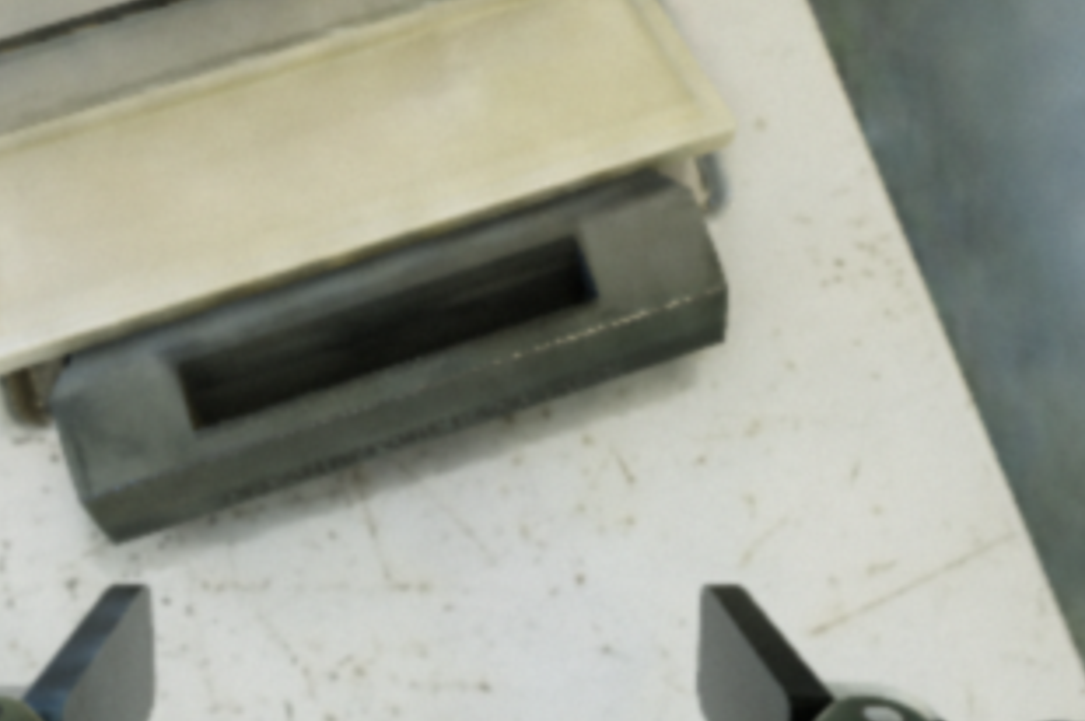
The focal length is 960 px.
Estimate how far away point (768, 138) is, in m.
0.296
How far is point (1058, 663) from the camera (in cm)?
27.1
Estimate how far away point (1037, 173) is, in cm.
36.7
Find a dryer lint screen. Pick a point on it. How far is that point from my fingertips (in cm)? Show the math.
Where the fingertips would meet: at (425, 606), depth ≈ 16.5 cm
Dryer lint screen: at (435, 299), depth ≈ 25.8 cm
Ahead = object depth − fingertip depth = 25.8 − 16.5 = 9.3 cm
Right of the fingertips ≈ 0.3 cm
Down from the fingertips ≈ -5.9 cm
Straight-line distance = √(ahead² + right² + down²) = √(9.3² + 0.3² + (-5.9)²) = 11.0 cm
